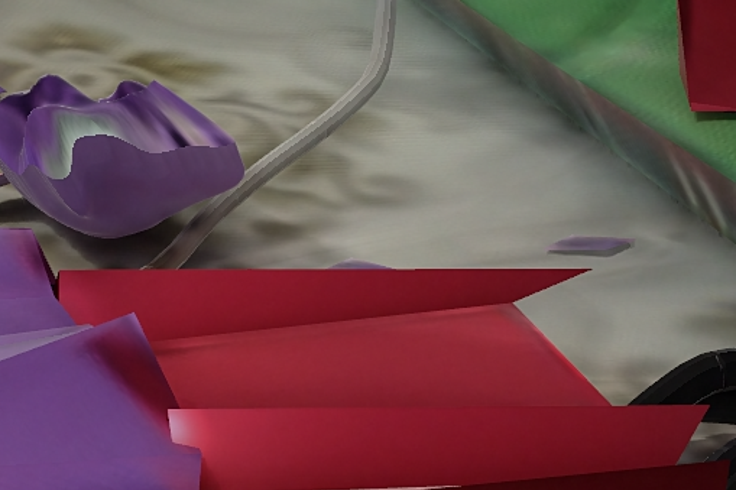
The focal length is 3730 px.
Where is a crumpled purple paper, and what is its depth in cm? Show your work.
Location: (73, 143)
Endpoints: (80, 231), (87, 96)
Span in the image = sqrt((87 - 80)**2 + (231 - 96)**2) = 135 px
Actual span ~ 3.3 cm
Distance from the camera = focal length * actual span / span in the image = 3730 * 3.3 / 135 = 91.2 cm
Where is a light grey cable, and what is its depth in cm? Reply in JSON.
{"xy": [164, 260], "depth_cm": 92.1}
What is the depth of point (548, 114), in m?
1.015
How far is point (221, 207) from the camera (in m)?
0.948
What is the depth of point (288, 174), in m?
0.977
